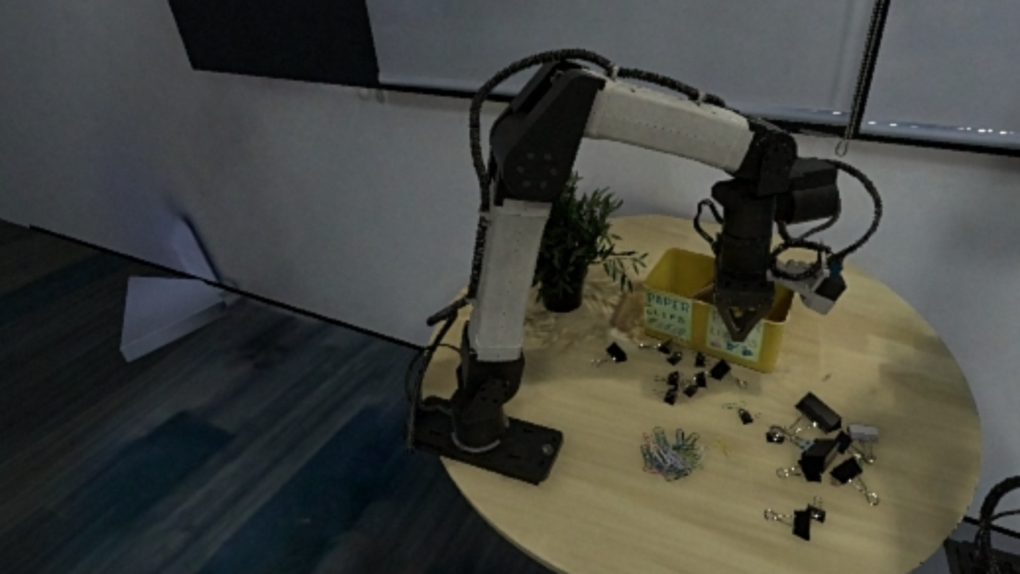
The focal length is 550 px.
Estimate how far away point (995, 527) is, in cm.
123.2
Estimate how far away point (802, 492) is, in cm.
62.2
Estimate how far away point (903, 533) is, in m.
0.577
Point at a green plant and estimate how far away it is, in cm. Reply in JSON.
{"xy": [584, 229], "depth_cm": 81.3}
